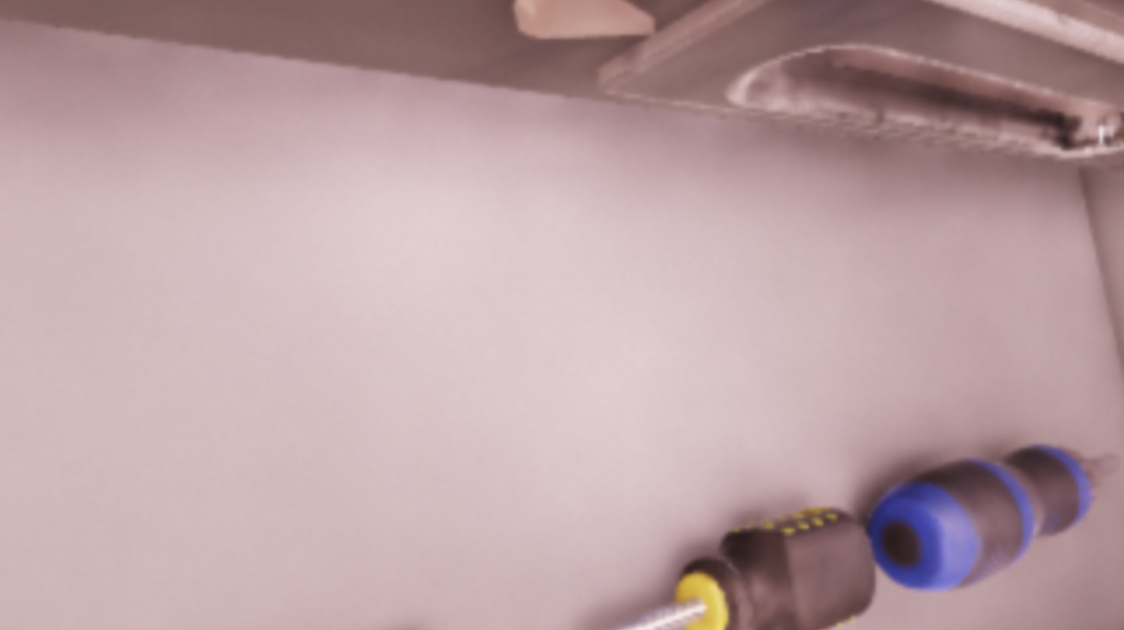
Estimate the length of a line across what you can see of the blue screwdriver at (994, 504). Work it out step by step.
Physical size ~ 3.4 cm
Endpoints: (980, 459), (1014, 562)
Size in the image = sqrt((1014 - 980)**2 + (562 - 459)**2) = 108 px
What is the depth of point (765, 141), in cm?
31.6
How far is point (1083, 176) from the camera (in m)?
0.479
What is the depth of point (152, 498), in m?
0.174
